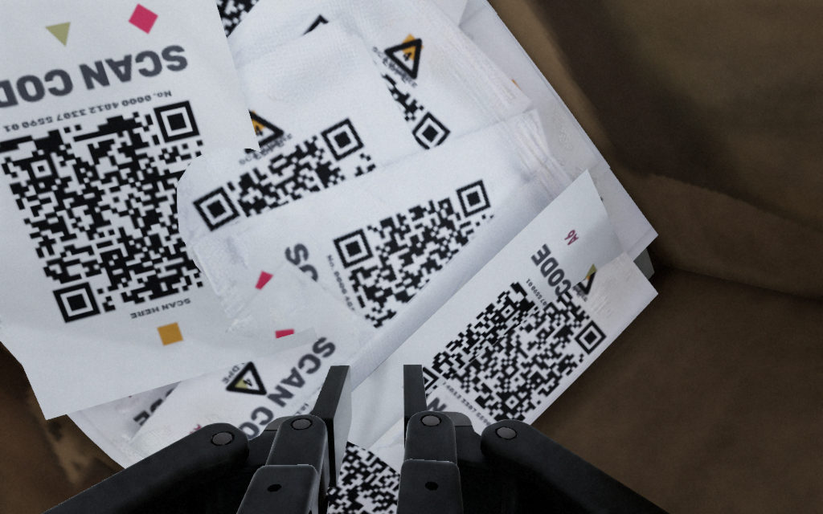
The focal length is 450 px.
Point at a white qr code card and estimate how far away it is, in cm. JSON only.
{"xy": [546, 254], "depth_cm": 18.9}
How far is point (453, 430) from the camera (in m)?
0.111
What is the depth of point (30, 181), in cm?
15.6
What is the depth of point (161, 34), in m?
0.156
